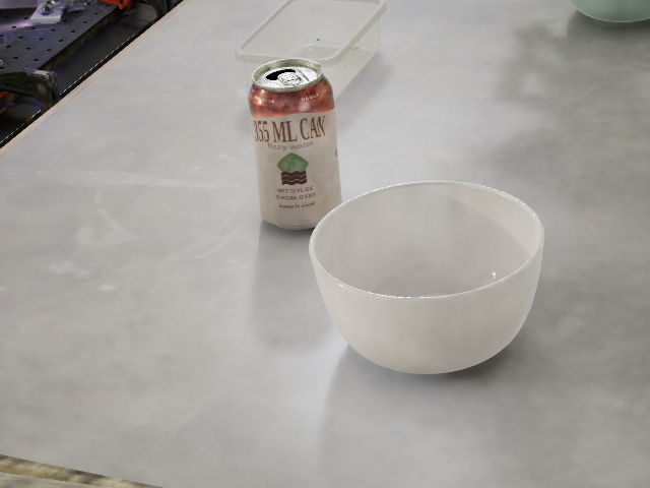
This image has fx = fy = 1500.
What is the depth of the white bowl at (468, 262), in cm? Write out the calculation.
Actual size ≈ 14.3 cm
Opposite edges: (316, 277), (539, 277)
Apparent size = 539 − 316 = 223 px
Distance = focal length × actual size ÷ apparent size = 1500 × 14.3 ÷ 223 = 96.2 cm
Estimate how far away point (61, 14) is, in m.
1.64
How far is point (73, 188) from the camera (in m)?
1.27
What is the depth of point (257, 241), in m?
1.17
